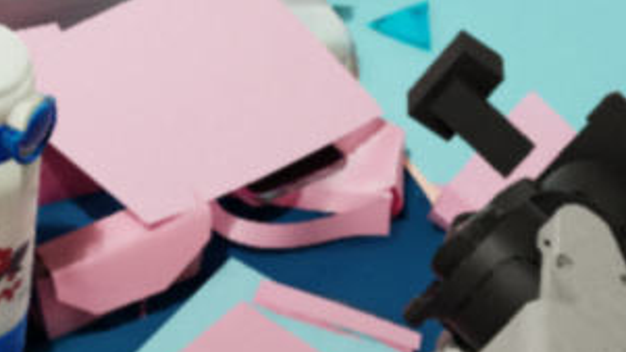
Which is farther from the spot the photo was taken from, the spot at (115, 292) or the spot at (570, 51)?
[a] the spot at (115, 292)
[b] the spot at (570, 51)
b
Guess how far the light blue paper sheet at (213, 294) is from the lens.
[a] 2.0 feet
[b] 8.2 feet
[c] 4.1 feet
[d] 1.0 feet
c
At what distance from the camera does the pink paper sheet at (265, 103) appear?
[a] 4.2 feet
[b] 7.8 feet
a
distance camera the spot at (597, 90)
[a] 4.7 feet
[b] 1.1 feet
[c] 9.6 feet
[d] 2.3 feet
a
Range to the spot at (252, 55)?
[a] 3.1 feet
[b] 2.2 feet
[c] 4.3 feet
c
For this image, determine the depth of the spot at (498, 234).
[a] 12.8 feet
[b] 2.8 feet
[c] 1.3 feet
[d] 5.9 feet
b
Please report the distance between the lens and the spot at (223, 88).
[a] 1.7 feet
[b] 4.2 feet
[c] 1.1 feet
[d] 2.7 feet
b
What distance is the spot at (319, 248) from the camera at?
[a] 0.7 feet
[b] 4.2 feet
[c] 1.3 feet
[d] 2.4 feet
b
